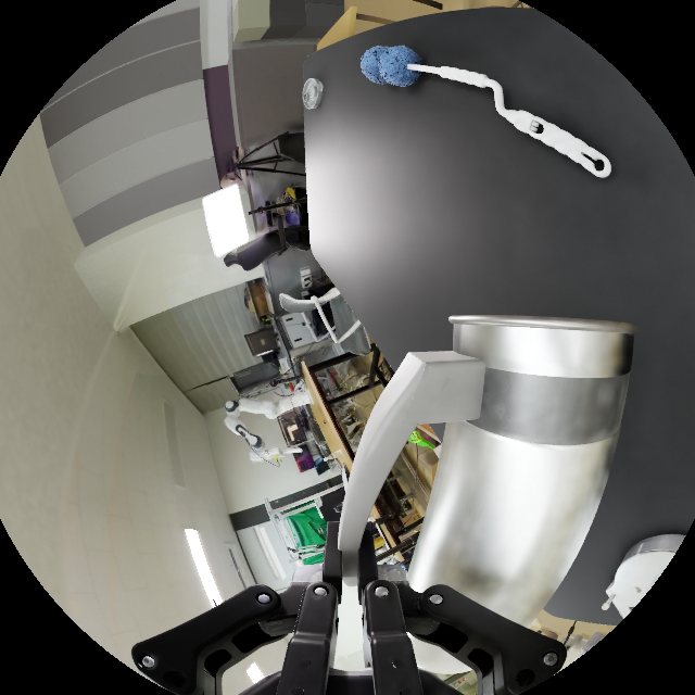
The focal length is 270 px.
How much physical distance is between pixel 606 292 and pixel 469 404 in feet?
0.687

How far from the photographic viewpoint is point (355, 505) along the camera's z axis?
8.3cm

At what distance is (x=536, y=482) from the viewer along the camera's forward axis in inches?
2.34

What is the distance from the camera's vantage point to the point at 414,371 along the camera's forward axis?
0.081 metres

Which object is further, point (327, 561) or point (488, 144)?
point (488, 144)

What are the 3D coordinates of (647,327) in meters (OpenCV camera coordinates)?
(0.245, -0.016, 0.117)

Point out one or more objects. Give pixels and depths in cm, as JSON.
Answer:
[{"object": "silver flask", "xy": [503, 545], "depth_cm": 6.3}, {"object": "flask lid", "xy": [311, 88], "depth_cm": 41.7}, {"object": "brush", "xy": [383, 66], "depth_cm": 19.3}]

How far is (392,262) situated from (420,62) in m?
0.347

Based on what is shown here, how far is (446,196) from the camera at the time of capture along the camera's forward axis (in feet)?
0.944

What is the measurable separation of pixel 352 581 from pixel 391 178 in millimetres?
480

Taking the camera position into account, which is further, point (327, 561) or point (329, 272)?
point (329, 272)

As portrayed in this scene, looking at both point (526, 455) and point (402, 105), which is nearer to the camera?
point (526, 455)

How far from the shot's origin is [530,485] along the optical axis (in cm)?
6.1

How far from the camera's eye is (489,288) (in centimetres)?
28.7

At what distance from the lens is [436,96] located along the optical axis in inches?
8.34

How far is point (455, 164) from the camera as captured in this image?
0.250m

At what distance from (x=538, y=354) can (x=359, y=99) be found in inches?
20.59

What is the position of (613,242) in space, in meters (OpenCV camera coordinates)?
(0.217, -0.086, 0.128)
